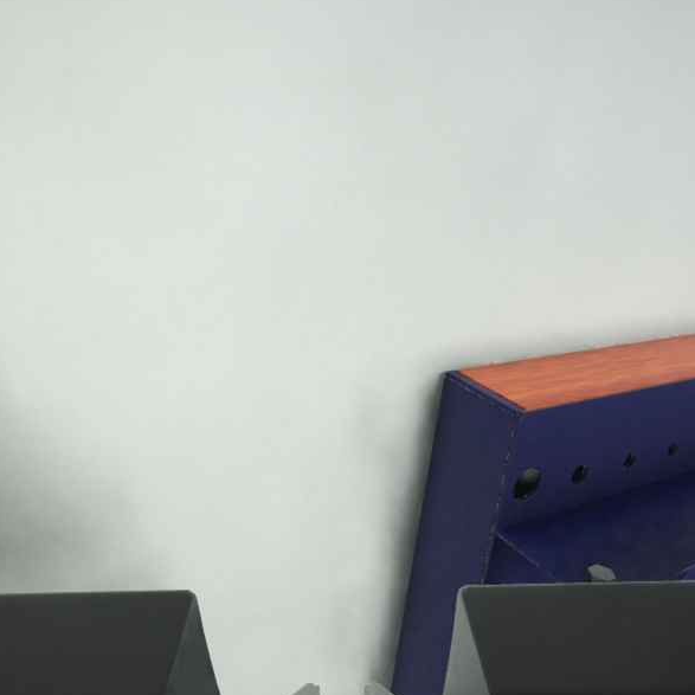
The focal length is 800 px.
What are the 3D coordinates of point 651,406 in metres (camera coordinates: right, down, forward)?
(0.090, 0.018, 0.237)

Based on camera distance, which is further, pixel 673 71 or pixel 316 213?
pixel 673 71

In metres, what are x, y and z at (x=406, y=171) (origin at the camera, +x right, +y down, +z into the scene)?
(0.014, -0.043, 0.196)

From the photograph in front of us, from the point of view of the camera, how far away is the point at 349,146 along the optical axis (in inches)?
7.27

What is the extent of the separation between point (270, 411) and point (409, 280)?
5.0 cm

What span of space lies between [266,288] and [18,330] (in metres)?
0.06

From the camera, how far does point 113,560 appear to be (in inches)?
7.42

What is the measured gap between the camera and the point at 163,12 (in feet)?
0.50

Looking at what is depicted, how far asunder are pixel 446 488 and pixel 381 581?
0.130ft

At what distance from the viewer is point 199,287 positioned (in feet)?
0.58

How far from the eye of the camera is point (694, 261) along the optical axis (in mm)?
279

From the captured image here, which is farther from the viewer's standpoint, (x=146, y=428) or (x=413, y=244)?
(x=413, y=244)

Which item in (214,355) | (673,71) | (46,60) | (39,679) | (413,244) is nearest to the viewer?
(39,679)

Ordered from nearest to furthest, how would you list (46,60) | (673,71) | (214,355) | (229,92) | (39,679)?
(39,679), (46,60), (229,92), (214,355), (673,71)

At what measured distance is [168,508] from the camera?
192 mm

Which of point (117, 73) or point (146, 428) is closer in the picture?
point (117, 73)

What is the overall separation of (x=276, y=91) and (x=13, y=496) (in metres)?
0.10

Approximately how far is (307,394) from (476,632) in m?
0.16

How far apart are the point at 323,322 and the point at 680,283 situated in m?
0.15

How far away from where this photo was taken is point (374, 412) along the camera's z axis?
219 millimetres

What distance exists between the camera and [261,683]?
0.762 feet

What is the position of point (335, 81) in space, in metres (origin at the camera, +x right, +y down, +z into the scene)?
(-0.003, -0.059, 0.177)

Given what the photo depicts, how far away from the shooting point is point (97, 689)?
1.76 inches
